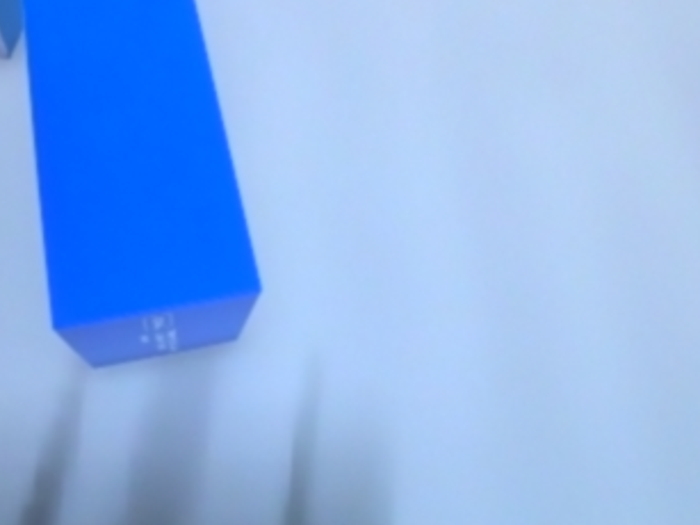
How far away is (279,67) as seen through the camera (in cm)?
34.2

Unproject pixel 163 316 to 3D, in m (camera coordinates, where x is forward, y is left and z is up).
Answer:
(0.197, 0.067, -0.019)

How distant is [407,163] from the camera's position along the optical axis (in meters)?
0.345

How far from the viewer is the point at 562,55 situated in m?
0.400

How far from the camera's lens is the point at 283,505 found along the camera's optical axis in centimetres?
27.2

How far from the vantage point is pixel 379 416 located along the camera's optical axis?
0.296 meters

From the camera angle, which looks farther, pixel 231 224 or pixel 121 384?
pixel 121 384

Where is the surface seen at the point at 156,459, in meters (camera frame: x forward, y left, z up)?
(0.261, 0.091, -0.089)

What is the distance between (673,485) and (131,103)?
1.007 feet

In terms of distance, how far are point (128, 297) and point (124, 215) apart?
0.030m

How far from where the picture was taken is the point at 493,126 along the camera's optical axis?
0.368 meters

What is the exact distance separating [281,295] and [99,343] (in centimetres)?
10.7

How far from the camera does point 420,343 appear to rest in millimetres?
313

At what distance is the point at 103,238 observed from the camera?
0.619 ft

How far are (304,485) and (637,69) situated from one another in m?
0.332

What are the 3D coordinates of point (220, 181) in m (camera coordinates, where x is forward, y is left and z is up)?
(0.207, 0.050, 0.030)

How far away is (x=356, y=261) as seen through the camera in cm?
31.7

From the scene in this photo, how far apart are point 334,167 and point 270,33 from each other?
0.326 ft

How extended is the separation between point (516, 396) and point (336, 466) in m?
0.098
